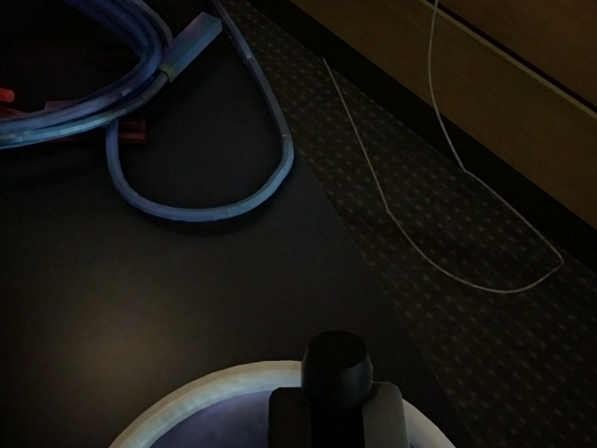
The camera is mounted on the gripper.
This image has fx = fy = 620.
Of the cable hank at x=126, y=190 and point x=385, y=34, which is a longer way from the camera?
point x=385, y=34
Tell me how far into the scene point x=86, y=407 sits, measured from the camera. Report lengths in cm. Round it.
24 cm
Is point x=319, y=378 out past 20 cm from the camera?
nope
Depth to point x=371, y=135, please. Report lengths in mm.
1192 mm
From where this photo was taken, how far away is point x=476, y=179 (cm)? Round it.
109 cm
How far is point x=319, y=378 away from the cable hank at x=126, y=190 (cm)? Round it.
20 cm
